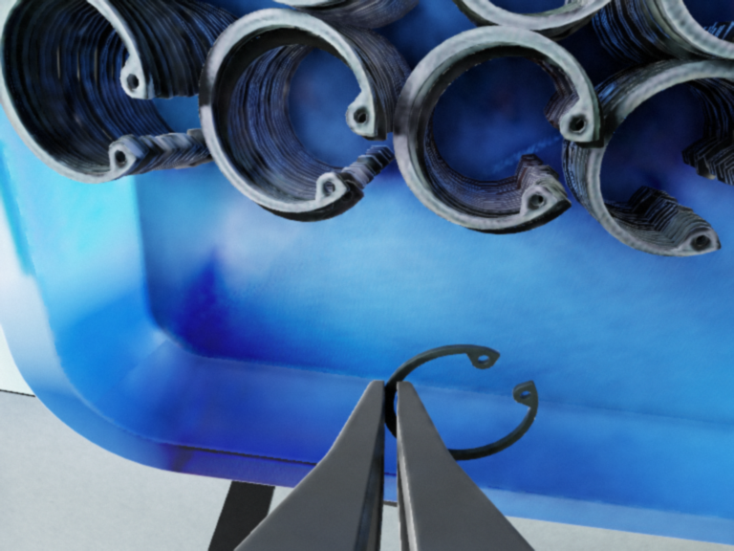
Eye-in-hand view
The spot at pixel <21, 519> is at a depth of 147.4 cm.
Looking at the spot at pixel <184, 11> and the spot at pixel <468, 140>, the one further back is the spot at pixel <468, 140>.
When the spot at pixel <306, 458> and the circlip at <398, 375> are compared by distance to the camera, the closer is the circlip at <398, 375>.
